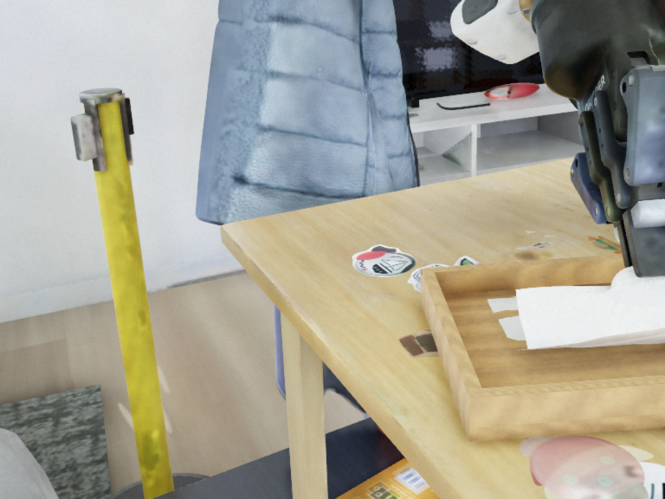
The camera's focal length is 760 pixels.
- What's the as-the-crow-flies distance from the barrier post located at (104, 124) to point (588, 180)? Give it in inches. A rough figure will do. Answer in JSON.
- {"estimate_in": 39}
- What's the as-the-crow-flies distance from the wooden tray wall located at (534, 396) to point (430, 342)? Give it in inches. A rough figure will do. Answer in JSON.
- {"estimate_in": 4}
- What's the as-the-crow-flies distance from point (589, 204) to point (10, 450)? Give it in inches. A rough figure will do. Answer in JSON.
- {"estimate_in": 39}
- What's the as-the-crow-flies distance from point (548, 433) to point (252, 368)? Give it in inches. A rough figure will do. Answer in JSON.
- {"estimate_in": 78}
